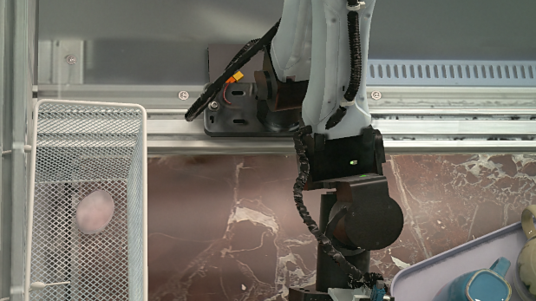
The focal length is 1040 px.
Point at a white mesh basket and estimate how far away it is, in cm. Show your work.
Position in the image: (140, 274)
Opposite edges: (23, 299), (147, 299)
Apparent span = 147 - 23 = 124 px
Actual span: about 10.3 cm
Distance = focal length * actual span / apparent span = 1040 * 10.3 / 124 = 86.4 cm
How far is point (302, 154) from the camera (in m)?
1.074
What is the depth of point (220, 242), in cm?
129.7
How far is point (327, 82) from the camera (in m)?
1.036
